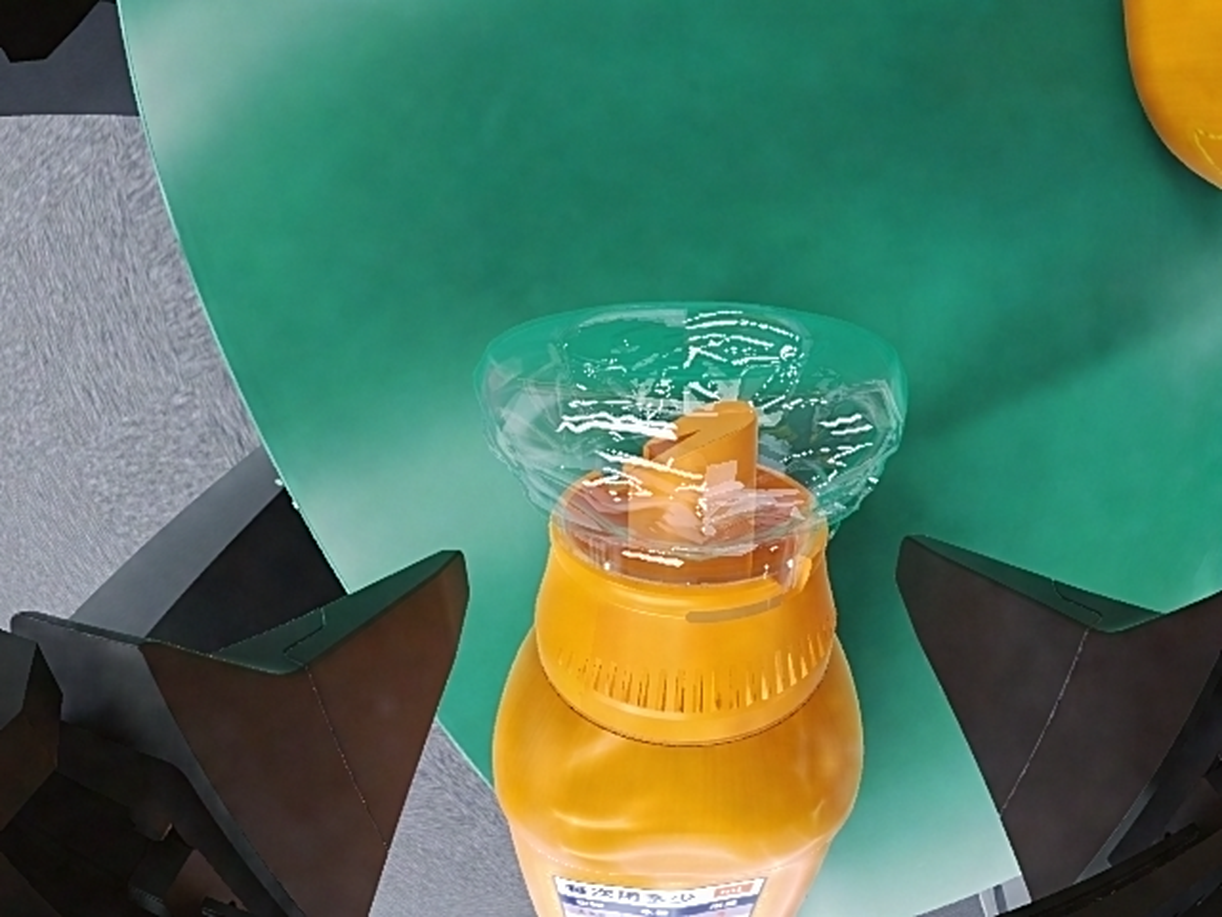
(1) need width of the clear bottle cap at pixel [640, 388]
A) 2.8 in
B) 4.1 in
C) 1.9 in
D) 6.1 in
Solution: C
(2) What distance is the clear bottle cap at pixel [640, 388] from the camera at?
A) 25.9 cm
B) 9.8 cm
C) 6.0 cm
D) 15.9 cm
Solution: C
